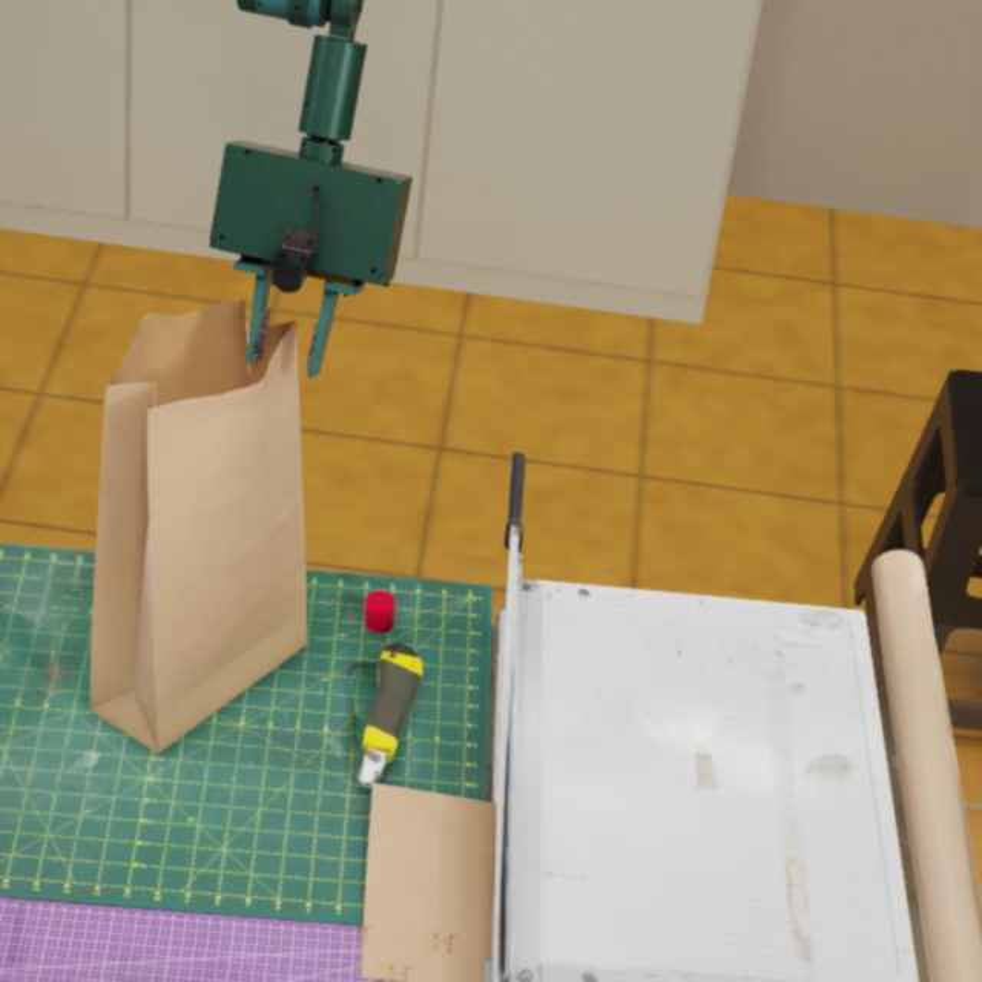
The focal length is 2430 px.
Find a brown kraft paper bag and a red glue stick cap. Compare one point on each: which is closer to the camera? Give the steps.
Brown kraft paper bag: at (175, 436), depth ≈ 198.0 cm
Red glue stick cap: at (384, 619), depth ≈ 230.4 cm
Depths: 198.0 < 230.4
Closer: brown kraft paper bag
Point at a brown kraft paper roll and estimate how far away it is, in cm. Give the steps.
Pixel: (933, 850)
Opposite edges: (899, 771), (957, 762)
Apparent span = √((957 - 899)² + (771 - 762)²) = 59 px
True span ≈ 5.3 cm
Depth = focal length · true span / apparent span = 2430 · 5.3 / 59 = 218.3 cm
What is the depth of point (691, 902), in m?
2.033
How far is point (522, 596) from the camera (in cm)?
231.6
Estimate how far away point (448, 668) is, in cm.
228.7
